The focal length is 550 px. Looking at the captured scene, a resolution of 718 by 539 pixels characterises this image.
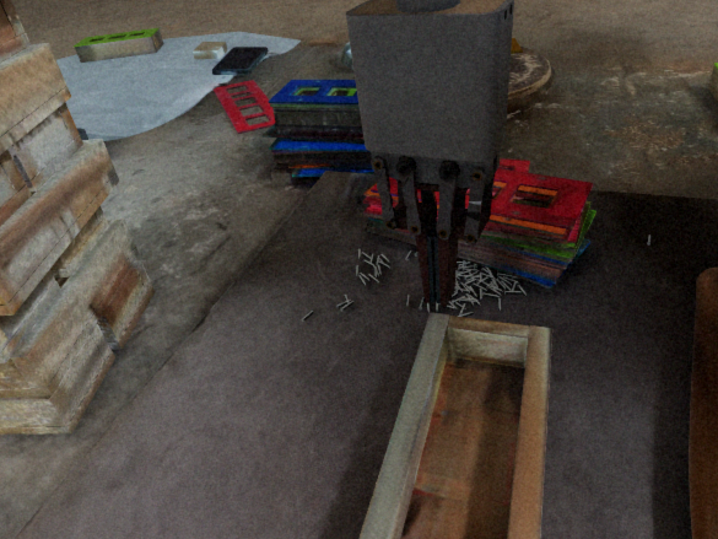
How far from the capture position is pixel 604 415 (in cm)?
34.7

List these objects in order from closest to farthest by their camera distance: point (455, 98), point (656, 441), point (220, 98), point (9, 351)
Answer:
point (455, 98) → point (656, 441) → point (9, 351) → point (220, 98)

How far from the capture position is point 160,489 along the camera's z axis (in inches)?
13.36

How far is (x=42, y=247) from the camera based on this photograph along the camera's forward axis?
15.37 inches

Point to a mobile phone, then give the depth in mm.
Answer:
(239,63), 1149 mm

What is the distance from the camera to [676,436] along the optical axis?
0.330m

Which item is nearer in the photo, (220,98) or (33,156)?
(33,156)

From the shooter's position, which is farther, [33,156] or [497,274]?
[497,274]

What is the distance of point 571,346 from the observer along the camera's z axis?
395mm

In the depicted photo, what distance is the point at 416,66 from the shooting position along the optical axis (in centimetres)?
29.4

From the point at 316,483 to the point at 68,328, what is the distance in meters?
0.243

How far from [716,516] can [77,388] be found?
1.440ft

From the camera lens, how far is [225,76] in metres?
1.115

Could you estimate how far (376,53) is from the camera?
0.300 m

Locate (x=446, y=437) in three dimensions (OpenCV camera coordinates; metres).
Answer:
(0.054, 0.103, 0.336)

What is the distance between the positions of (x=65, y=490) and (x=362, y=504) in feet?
0.611

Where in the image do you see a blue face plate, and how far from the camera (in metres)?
(349,100), 0.666 metres

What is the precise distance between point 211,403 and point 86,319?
152 millimetres

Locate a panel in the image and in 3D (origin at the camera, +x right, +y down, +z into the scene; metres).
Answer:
(322, 118), at (-0.045, -0.187, 0.679)

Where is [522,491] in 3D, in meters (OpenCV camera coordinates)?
(0.082, 0.111, 0.273)
